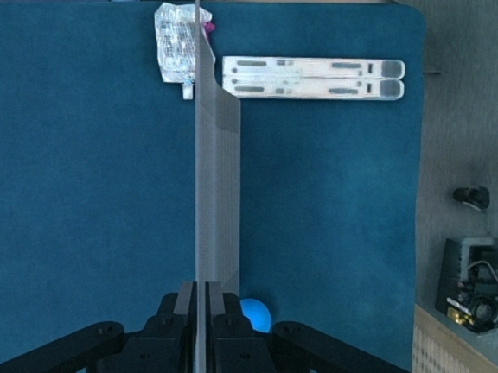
### Before the grasp: does the white folded laptop stand fit within a 150 millimeters grip aperture? Return a boolean.
True

### Depth reading at the white folded laptop stand? Answer in mm.
The distance from the camera to the white folded laptop stand is 573 millimeters.

### Give me a length estimate for the white folded laptop stand. Answer in mm.
At its longest, the white folded laptop stand measures roughly 269 millimeters.

